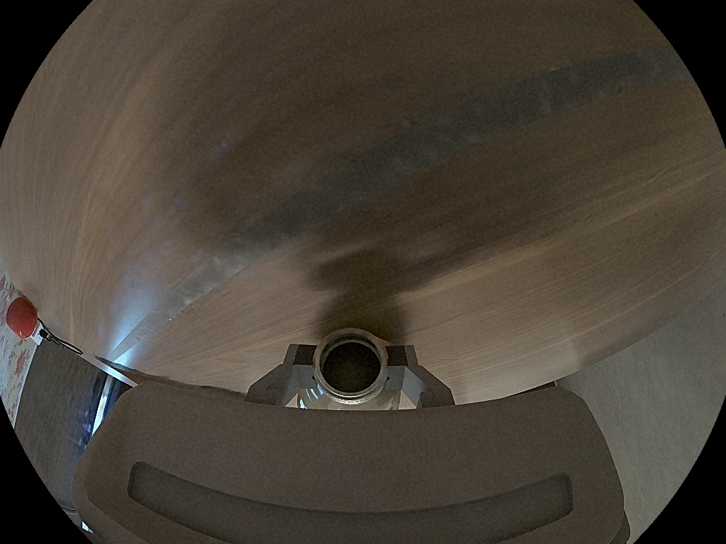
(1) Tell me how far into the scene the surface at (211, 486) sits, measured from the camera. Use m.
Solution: 0.051 m.
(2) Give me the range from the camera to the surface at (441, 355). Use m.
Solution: 0.222 m.
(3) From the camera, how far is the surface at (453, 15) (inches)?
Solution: 2.0 in.
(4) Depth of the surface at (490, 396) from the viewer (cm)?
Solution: 37.2 cm.
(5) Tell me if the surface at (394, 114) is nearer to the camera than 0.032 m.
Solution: Nope.
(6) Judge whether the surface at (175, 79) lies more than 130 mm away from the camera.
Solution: Nope.
